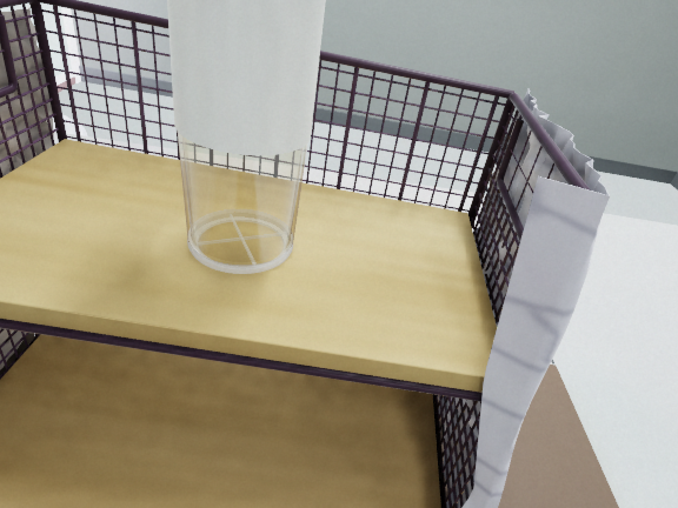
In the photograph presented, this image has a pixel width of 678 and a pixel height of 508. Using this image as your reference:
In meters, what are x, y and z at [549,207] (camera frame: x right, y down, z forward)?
(0.080, -0.018, 0.174)

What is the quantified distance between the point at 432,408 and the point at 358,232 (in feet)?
0.484

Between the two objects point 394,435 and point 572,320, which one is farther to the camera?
point 572,320

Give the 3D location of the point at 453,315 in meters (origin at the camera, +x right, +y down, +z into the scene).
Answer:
(0.061, 0.033, 0.243)

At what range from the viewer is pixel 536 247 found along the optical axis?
18.0 cm

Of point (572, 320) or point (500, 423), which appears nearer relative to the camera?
point (500, 423)

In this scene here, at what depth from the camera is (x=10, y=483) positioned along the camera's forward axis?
0.270 meters

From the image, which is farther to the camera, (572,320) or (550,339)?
(572,320)

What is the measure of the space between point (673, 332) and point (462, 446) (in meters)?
0.360

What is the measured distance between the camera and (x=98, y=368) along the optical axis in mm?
338

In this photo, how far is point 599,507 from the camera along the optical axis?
0.311 meters

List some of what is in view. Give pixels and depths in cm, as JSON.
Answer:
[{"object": "tall glass", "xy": [246, 214], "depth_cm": 22.6}]

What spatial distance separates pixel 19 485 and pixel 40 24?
0.878 ft

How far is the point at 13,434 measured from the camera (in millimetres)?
293

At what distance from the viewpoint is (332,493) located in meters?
0.284

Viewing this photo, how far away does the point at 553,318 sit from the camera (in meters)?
0.188

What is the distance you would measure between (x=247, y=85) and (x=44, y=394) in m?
0.252

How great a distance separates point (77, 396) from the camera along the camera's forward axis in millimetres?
318
